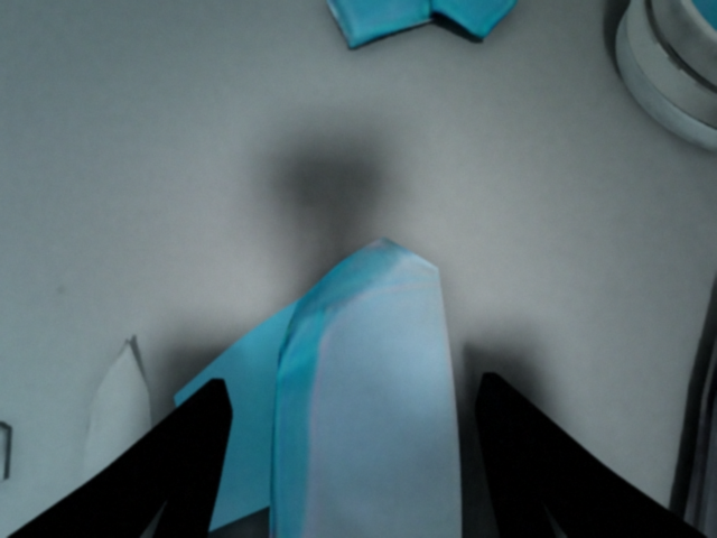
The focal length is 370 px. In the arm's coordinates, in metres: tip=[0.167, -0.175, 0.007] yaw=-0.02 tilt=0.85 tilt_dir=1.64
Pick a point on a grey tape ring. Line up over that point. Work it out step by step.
Grey tape ring: pixel (630, 65)
Going straight down, the gripper lands at: (354, 392)
Error right in the image ≈ 0.090 m
Error up in the image ≈ 0.101 m
Image right, in the arm's axes = (cos(yaw), sin(yaw)) = (cos(-0.02), sin(-0.02)) = (1.000, -0.020)
Image up, in the arm's axes = (-sin(yaw), cos(yaw)) = (0.020, 1.000)
Move = error right × image right + error up × image up = 0.090 × (1.000, -0.020) + 0.101 × (0.020, 1.000) = (0.092, 0.099) m
New position = tip + move = (0.167, -0.175) + (0.092, 0.099) = (0.259, -0.076) m
Length of the move = √(0.092² + 0.099²) = 0.135 m
Lined up before moving (within 0.02 m)? 0.135 ≥ 0.02, so no
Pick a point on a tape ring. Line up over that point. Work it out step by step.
Tape ring: pixel (645, 48)
Going straight down, the gripper lands at: (354, 392)
Error right in the image ≈ 0.089 m
Error up in the image ≈ 0.099 m
Image right, in the arm's axes = (cos(yaw), sin(yaw)) = (cos(-0.02), sin(-0.02)) = (1.000, -0.020)
Image up, in the arm's axes = (-sin(yaw), cos(yaw)) = (0.020, 1.000)
Move = error right × image right + error up × image up = 0.089 × (1.000, -0.020) + 0.099 × (0.020, 1.000) = (0.091, 0.097) m
New position = tip + move = (0.167, -0.175) + (0.091, 0.097) = (0.258, -0.078) m
Length of the move = √(0.091² + 0.097²) = 0.133 m
Lined up before moving (within 0.02 m)? 0.133 ≥ 0.02, so no
